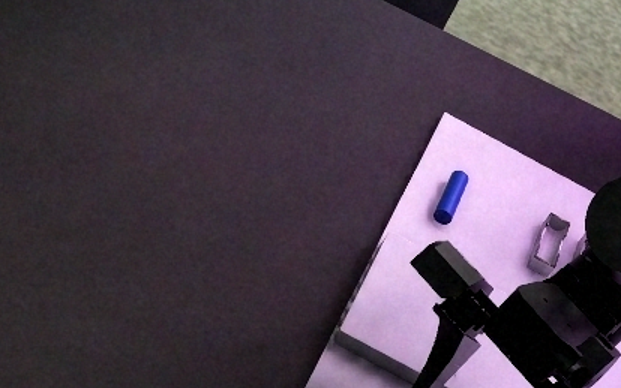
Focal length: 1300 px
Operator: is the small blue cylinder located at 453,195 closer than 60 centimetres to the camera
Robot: No
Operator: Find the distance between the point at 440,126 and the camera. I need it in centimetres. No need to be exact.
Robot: ~106 centimetres
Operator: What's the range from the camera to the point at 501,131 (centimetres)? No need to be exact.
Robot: ~109 centimetres
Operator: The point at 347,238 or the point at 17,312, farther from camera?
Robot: The point at 347,238
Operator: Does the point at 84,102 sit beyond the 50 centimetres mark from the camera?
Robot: Yes
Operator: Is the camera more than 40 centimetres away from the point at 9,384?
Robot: Yes
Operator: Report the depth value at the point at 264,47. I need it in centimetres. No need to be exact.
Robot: ~106 centimetres
